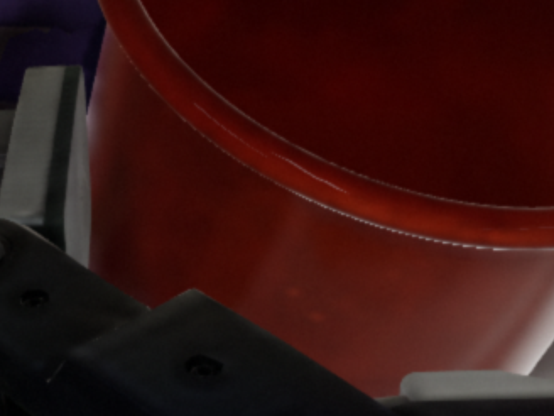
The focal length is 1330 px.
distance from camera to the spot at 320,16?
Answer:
231 mm
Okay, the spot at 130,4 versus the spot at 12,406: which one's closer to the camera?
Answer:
the spot at 12,406
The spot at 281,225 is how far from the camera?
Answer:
159 mm
